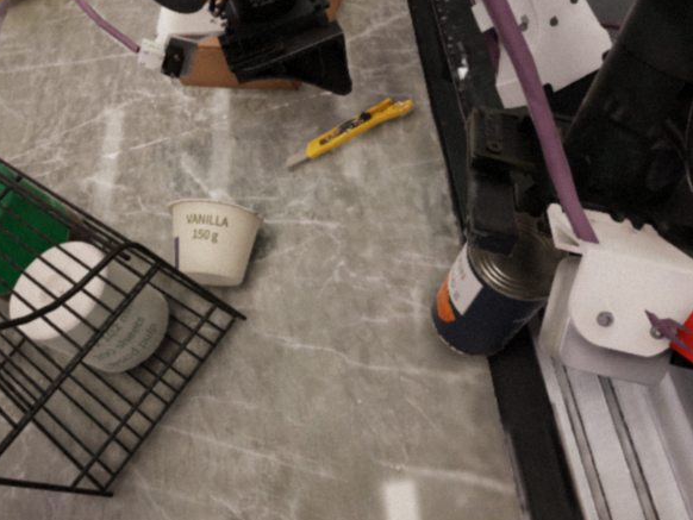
Which of these is closer to the viewer: the yellow box cutter at (x=316, y=149) or the white vanilla yogurt cup at (x=224, y=245)?
The white vanilla yogurt cup

Out of pixel (x=606, y=500) and pixel (x=222, y=270), which one is the farther away?
Pixel (x=222, y=270)

Depth of pixel (x=224, y=419) from the viewer (inches)?
19.0 inches

In this picture, how far from the camera is the black wire rack at (x=118, y=251) (inches)?
14.8 inches

What's the depth of pixel (x=286, y=496) in this frame (inches)?
17.0 inches

How far does the camera sit from pixel (x=586, y=24) (inches)?
12.5 inches

How much further from the lens than pixel (x=593, y=239) is pixel (x=222, y=157) (inches)?
18.2 inches

Based on this photo, what's the distance between the white vanilla yogurt cup at (x=224, y=245) and the black wire rack at (x=118, y=251) (inches)?
5.3 inches

